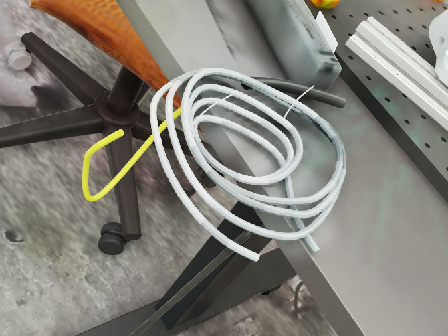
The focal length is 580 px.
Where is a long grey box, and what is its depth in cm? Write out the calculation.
Pixel: (303, 39)
Endpoints: (264, 34), (309, 10)
Size in pixels = sqrt((309 - 264)**2 + (34 - 10)**2) = 51 px
True size ~ 4.3 cm
Depth = focal length * true size / size in pixels = 580 * 4.3 / 51 = 48.9 cm
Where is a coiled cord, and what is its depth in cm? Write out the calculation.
Pixel: (198, 73)
Endpoints: (150, 118), (331, 208)
Size in pixels = sqrt((331 - 150)**2 + (208 - 118)**2) = 202 px
True size ~ 13.1 cm
Depth = focal length * true size / size in pixels = 580 * 13.1 / 202 = 37.6 cm
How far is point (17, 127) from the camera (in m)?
1.166
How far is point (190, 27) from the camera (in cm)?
46.0
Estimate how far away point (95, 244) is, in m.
1.182
